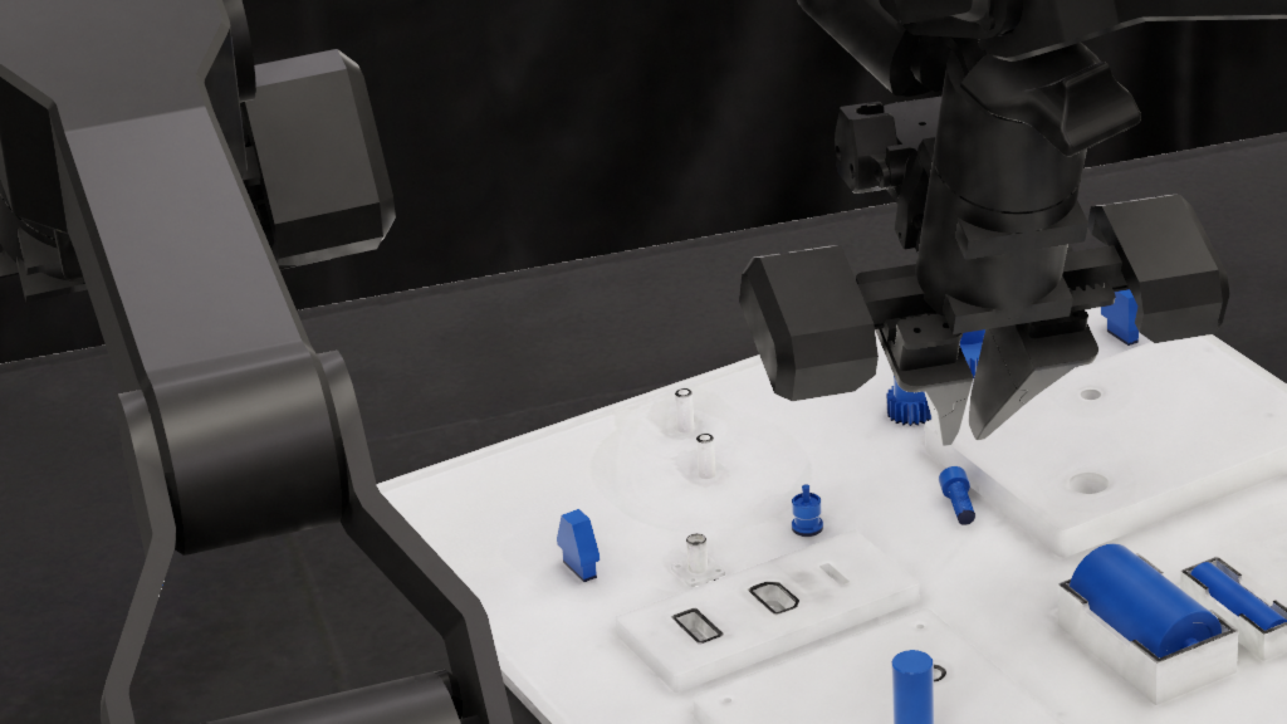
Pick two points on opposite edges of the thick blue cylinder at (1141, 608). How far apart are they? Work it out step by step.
Actual span ≈ 3.0 cm
Endpoints: (1122, 634), (1166, 577)
Span in the image = √((1166 − 1122)² + (634 − 577)²) = 72 px
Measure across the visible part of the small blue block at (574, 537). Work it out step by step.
Actual span ≈ 3.0 cm
Endpoints: (568, 513), (586, 581)
Span in the image = √((586 − 568)² + (581 − 513)²) = 70 px
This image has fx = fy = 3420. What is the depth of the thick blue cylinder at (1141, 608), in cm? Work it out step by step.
Depth = focal length × actual span ÷ span in the image = 3420 × 3.0 ÷ 72 = 142.5 cm
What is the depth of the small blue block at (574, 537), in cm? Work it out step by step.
Depth = focal length × actual span ÷ span in the image = 3420 × 3.0 ÷ 70 = 146.6 cm
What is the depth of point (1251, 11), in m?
1.126
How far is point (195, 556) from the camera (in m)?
1.481
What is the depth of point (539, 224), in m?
2.577
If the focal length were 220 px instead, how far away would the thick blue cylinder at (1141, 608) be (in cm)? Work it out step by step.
Depth = focal length × actual span ÷ span in the image = 220 × 3.0 ÷ 72 = 9.2 cm
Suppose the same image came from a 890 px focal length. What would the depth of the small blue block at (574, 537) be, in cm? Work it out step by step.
Depth = focal length × actual span ÷ span in the image = 890 × 3.0 ÷ 70 = 38.1 cm
